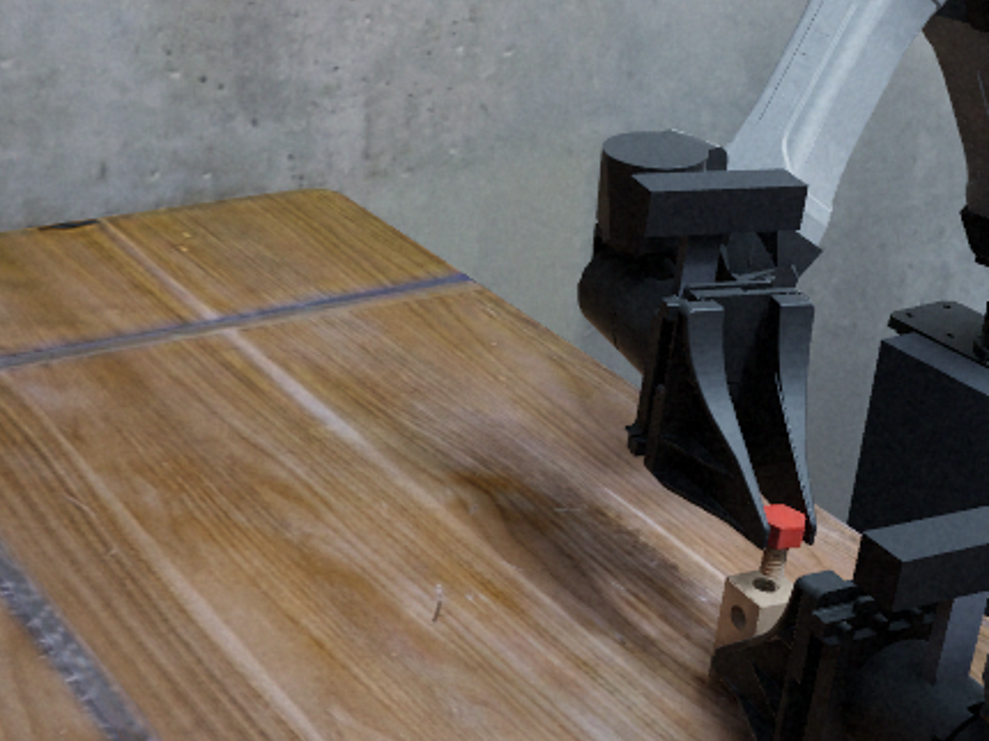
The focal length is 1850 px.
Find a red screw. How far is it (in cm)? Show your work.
Position in the image: (790, 535)
Endpoints: (779, 577), (785, 506)
Size in pixels = sqrt((785 - 779)^2 + (577 - 506)^2) = 71 px
Physical size: about 3.6 cm
Depth = focal length * physical size / size in pixels = 1850 * 3.6 / 71 = 93.8 cm
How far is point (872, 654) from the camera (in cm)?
83.4
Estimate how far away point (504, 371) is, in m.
1.286
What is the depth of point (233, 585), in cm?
101.9
